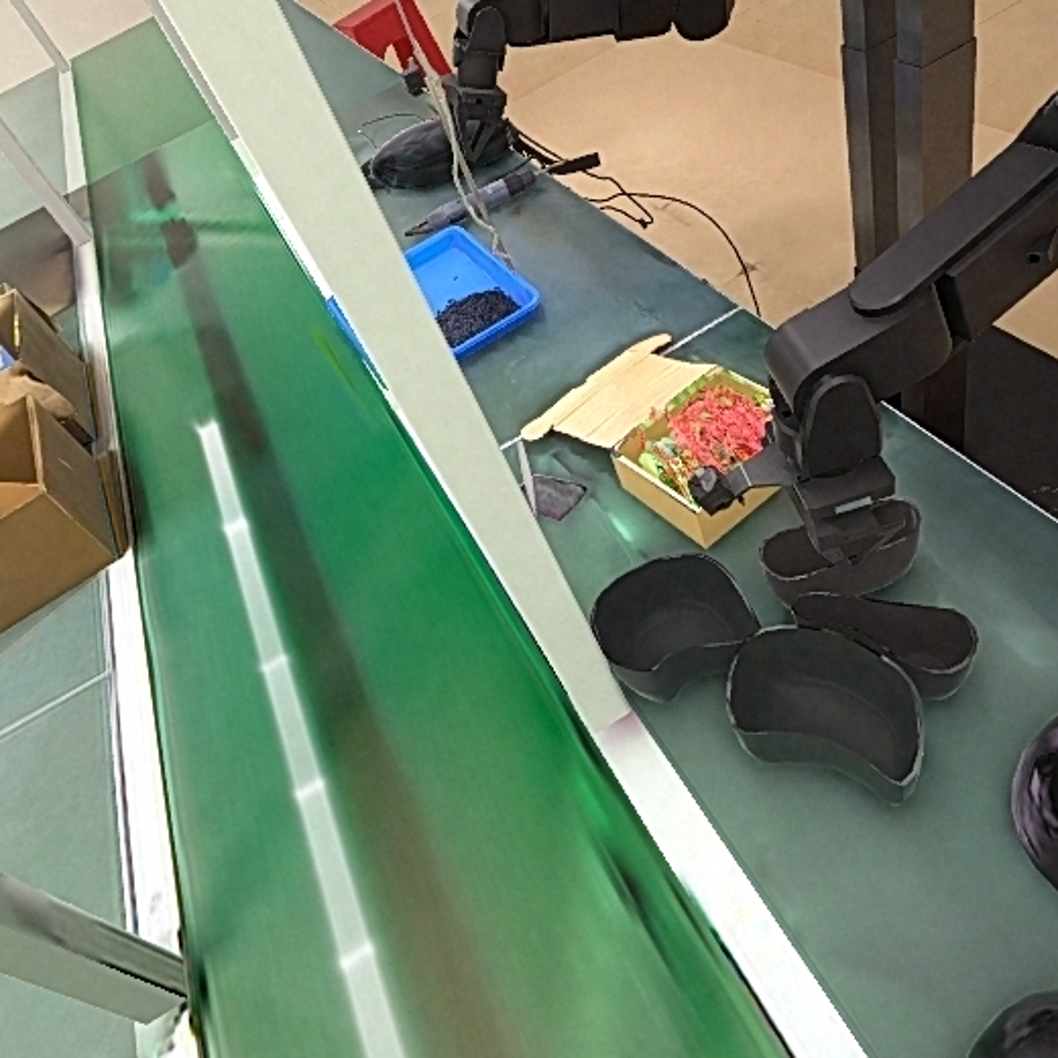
Edge to edge, the black open housing at pixel [825, 674] spans 10.1 centimetres.
